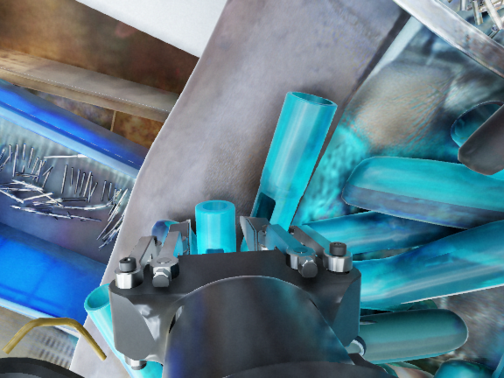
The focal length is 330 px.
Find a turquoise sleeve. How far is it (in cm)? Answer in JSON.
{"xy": [211, 230], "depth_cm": 22.0}
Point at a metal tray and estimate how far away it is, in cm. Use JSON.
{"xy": [472, 44], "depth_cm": 16.1}
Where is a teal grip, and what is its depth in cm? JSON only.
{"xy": [484, 248], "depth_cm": 16.7}
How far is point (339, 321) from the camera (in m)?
0.111
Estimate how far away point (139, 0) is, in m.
0.504
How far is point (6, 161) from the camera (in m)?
0.566
